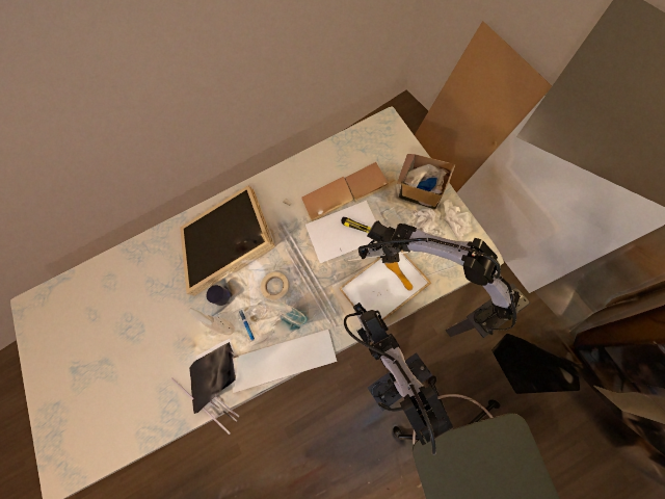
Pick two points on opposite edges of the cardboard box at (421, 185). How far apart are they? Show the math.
Physical span: about 19.7 cm
Edges: (416, 203), (431, 158)
Span in the image = sqrt((431 - 416)^2 + (203 - 158)^2) = 47 px
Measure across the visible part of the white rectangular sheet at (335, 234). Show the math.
Physical span: about 29.1 cm
Edges: (312, 244), (374, 219)
Span in the image = sqrt((374 - 312)^2 + (244 - 219)^2) = 67 px
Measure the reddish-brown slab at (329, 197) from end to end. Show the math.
Physical span: about 21.3 cm
Edges: (306, 209), (348, 188)
Span in the image = sqrt((348 - 306)^2 + (209 - 188)^2) = 47 px
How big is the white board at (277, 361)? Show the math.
Physical span: about 39.8 cm
Edges: (235, 374), (332, 345)
Span in the image = sqrt((332 - 235)^2 + (374 - 345)^2) = 101 px
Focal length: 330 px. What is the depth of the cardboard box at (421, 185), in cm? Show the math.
Distance = focal length * physical span / span in the image = 330 * 19.7 / 47 = 138.3 cm
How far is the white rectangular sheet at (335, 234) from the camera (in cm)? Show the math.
Distance = focal length * physical span / span in the image = 330 * 29.1 / 67 = 143.3 cm
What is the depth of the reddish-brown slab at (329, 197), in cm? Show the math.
Distance = focal length * physical span / span in the image = 330 * 21.3 / 47 = 149.6 cm
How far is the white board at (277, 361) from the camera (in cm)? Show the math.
Distance = focal length * physical span / span in the image = 330 * 39.8 / 101 = 130.0 cm
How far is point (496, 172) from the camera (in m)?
1.828
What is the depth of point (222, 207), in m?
1.517
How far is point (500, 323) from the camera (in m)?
1.235
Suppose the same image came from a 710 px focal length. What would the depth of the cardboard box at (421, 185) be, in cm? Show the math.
Distance = focal length * physical span / span in the image = 710 * 19.7 / 47 = 297.6 cm
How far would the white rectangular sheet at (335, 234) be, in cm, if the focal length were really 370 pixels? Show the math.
Distance = focal length * physical span / span in the image = 370 * 29.1 / 67 = 160.7 cm
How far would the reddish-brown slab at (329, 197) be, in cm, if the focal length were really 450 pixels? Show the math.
Distance = focal length * physical span / span in the image = 450 * 21.3 / 47 = 203.9 cm
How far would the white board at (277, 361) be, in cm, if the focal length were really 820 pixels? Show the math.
Distance = focal length * physical span / span in the image = 820 * 39.8 / 101 = 323.1 cm
